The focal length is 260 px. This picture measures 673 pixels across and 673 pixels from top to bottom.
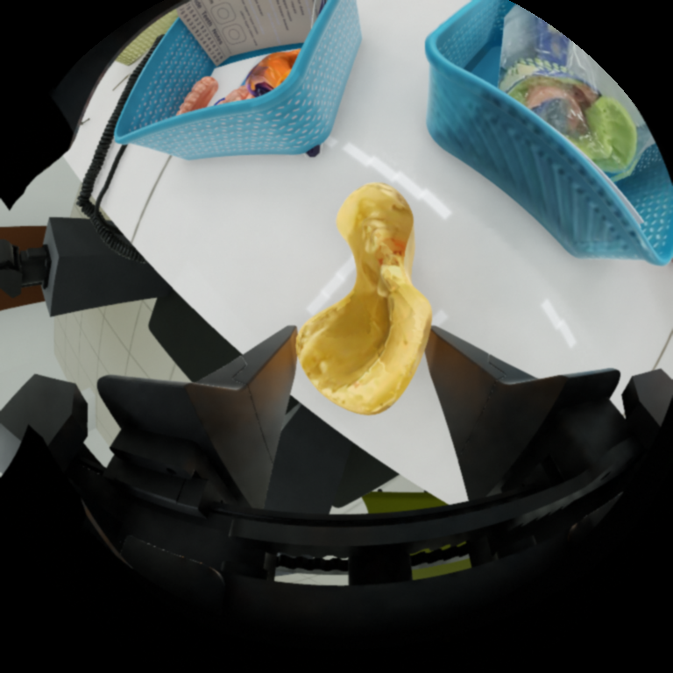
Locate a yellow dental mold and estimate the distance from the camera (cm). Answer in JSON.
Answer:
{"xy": [390, 340], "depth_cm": 8.8}

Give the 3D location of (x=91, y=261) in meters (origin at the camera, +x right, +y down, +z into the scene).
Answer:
(-0.449, -0.137, 0.313)

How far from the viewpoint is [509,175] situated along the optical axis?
94 mm

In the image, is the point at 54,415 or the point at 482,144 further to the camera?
the point at 482,144

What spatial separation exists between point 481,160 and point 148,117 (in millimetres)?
226

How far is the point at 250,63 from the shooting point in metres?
0.118

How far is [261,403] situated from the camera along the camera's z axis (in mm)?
71

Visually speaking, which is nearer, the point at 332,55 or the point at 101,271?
the point at 332,55

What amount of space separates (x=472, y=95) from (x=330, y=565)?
0.156 m

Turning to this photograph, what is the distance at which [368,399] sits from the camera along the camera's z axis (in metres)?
0.081

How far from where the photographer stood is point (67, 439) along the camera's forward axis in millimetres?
25

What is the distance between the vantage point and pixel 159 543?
0.031m

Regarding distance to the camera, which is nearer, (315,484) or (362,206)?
(362,206)

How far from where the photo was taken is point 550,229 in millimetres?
105

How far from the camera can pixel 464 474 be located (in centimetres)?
7.4

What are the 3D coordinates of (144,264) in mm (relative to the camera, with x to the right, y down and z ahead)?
(-425, -160, 451)

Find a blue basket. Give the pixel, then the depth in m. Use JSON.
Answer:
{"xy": [151, 116], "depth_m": 0.108}

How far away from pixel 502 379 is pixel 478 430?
1.9 centimetres

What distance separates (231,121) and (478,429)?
164 millimetres
